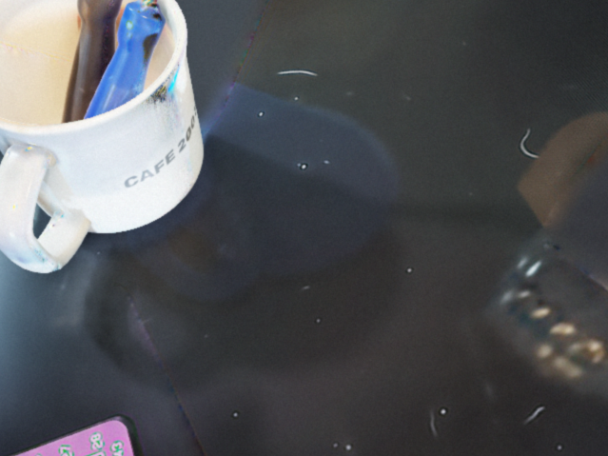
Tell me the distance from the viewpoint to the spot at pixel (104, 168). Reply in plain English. Estimated at 9.2 in.
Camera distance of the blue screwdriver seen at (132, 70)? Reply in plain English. Roughly 9.9 in from the viewpoint.
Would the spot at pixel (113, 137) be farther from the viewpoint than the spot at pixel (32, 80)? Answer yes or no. No.
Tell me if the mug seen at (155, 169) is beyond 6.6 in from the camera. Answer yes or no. Yes.
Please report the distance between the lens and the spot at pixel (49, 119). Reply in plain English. That's 11.5 in.
